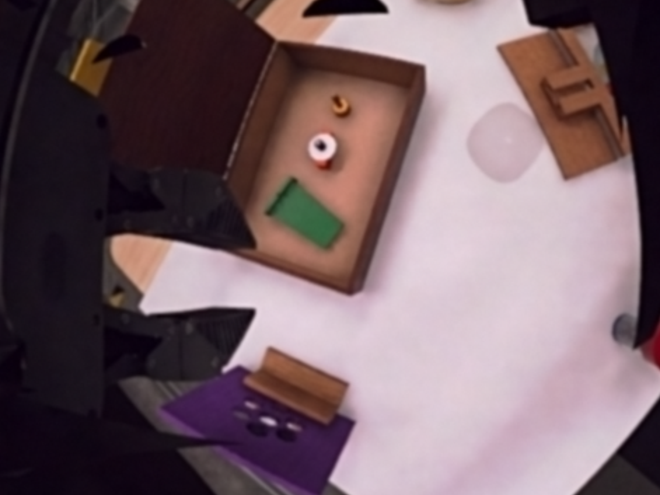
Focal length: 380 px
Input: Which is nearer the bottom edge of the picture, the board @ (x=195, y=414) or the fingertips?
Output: the board @ (x=195, y=414)
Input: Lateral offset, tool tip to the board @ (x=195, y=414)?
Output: left 5.0 cm
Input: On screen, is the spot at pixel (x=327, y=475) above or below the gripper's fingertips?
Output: below
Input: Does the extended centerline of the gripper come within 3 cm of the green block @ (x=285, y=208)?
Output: no
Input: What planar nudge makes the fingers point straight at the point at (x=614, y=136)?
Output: right 28.7 cm and up 12.7 cm
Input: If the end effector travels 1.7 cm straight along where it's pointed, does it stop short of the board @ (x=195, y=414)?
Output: yes
